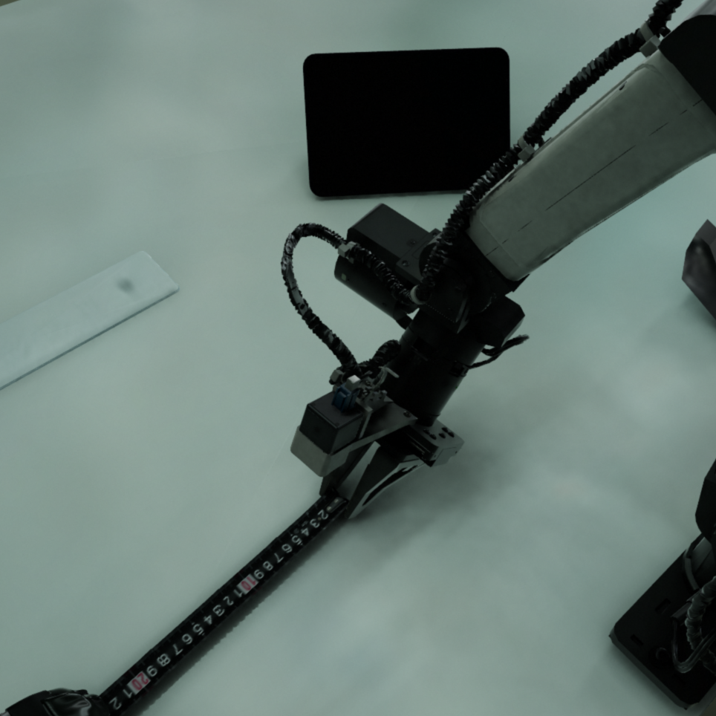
Prompt: depth from camera for the white flat strip @ <109, 298>
Response: 76.1 centimetres

Prompt: I'd like the distance from the camera to the black tablet @ <426, 132>.
Response: 85.4 centimetres

Prompt: How far is the point at <457, 633> from where the picture was taken?
Response: 57.3 centimetres

Prompt: I need to know which of the point at <224, 376> and the point at <128, 679> is farther from the camera.
Response: The point at <224, 376>

Prompt: Please determine whether the point at <470, 264> is closer to the camera than the point at <654, 402>.
Response: Yep

Prompt: Does the gap between the lens and the point at <328, 69> exceed 200 centimetres?
Response: Nope

Prompt: Where along the depth axis is the point at <255, 21>, counting from the camera?
Response: 108.7 centimetres

